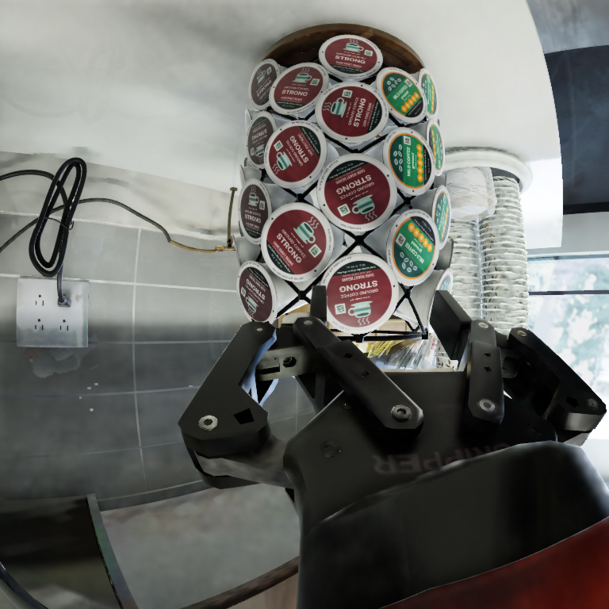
| d(the round cup tray @ x=521, y=175, the coffee pod @ x=365, y=293) | 16.4 inches. |
| the round cup tray @ x=521, y=175 or the coffee pod @ x=365, y=293 in front | The coffee pod. |
| farther item, the point at x=62, y=66 vs the point at x=40, y=201 | The point at x=40, y=201. |
| direct distance the point at x=242, y=278–the point at x=62, y=66 | 12.6 inches. |
| camera depth of the point at x=525, y=78 | 7.8 inches. |
| distance from camera to the point at x=242, y=278 | 8.8 inches. |
